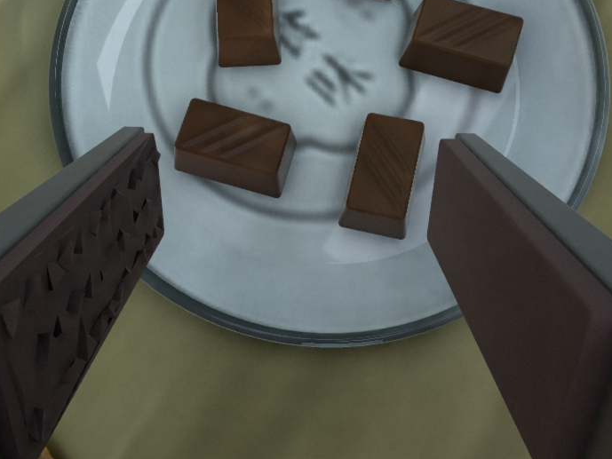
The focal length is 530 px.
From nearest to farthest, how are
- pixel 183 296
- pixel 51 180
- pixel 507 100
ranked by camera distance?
pixel 51 180, pixel 183 296, pixel 507 100

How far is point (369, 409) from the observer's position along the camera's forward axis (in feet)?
0.546

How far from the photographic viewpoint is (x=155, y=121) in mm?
182

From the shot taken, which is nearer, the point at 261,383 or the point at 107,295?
the point at 107,295

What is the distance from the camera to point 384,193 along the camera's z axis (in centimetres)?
15.9

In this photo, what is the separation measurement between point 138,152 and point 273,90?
0.360 ft

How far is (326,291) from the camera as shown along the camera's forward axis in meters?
0.167

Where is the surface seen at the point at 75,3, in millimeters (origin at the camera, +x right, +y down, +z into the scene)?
(-78, -77, 181)

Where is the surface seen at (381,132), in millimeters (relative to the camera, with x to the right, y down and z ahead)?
(23, -30, 164)

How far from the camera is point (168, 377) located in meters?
0.169

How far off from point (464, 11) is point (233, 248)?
108 millimetres

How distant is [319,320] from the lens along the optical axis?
161mm

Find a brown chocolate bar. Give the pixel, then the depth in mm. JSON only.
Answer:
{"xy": [249, 136], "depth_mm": 163}

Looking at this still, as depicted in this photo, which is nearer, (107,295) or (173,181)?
(107,295)

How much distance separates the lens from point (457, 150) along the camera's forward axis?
0.276 ft

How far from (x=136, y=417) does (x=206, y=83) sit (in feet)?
0.374

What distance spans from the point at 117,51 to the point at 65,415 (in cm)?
12.4

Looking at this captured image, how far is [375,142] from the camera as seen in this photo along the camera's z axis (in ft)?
0.536
